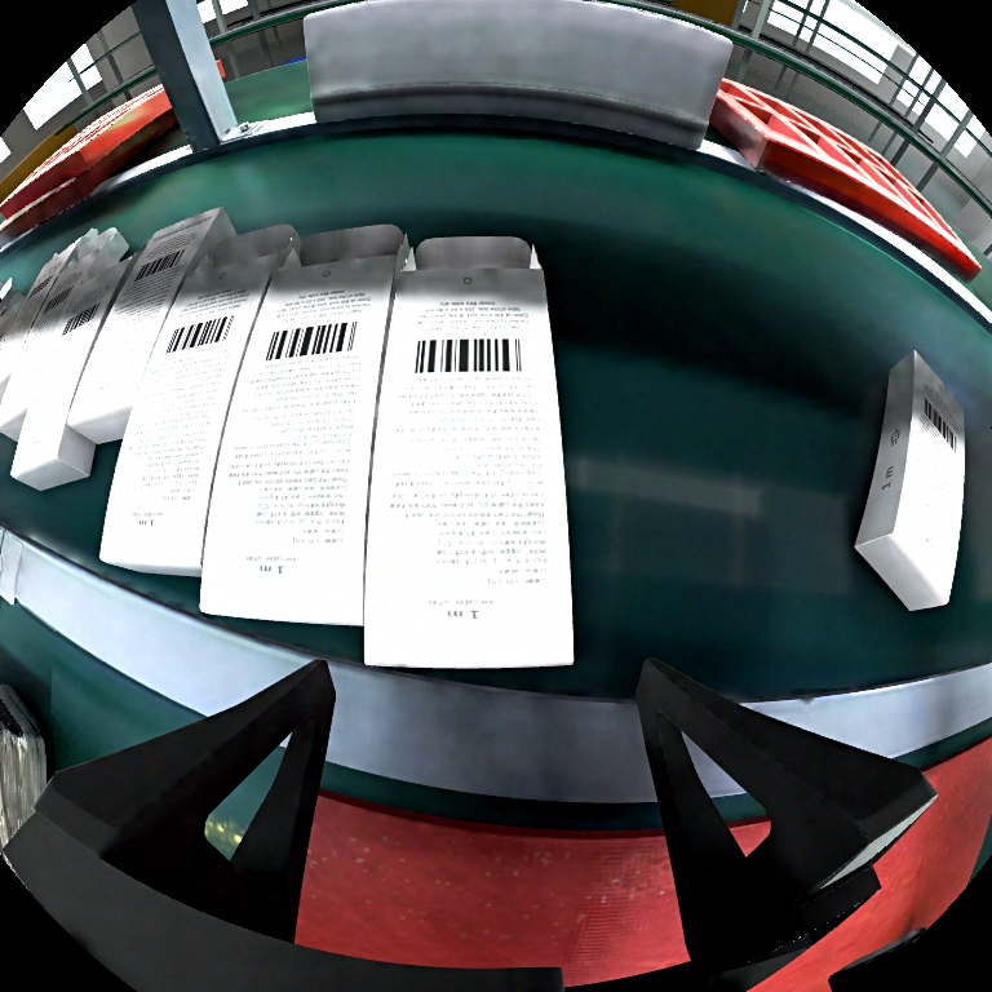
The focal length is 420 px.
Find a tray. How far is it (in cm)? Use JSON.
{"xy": [782, 150], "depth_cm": 21.3}
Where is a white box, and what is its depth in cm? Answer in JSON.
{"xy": [454, 545], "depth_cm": 12.6}
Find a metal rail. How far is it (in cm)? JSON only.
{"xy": [411, 720], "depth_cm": 12.6}
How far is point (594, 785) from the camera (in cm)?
12.0
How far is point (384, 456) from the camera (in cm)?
13.5
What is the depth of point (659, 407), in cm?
17.6
